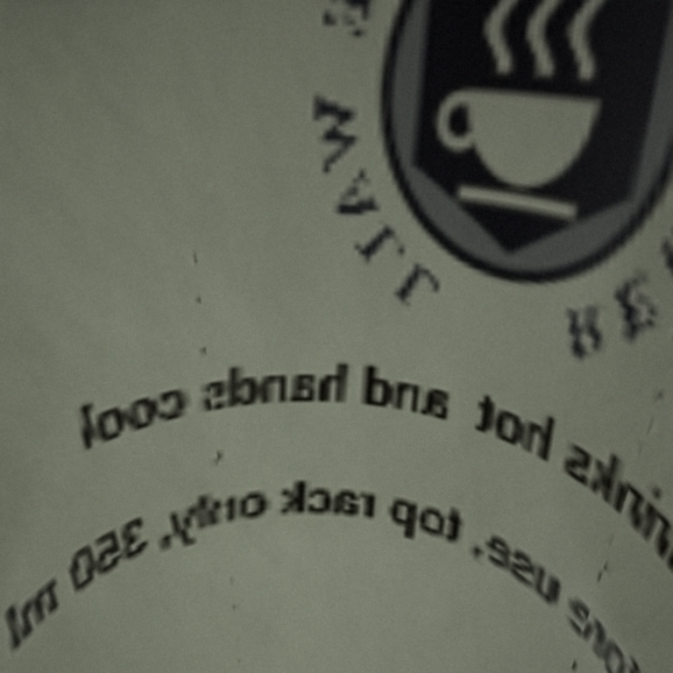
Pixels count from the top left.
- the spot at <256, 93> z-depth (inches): 2.9
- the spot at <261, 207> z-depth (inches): 3.0
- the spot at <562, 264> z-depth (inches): 2.7
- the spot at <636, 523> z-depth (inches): 2.5
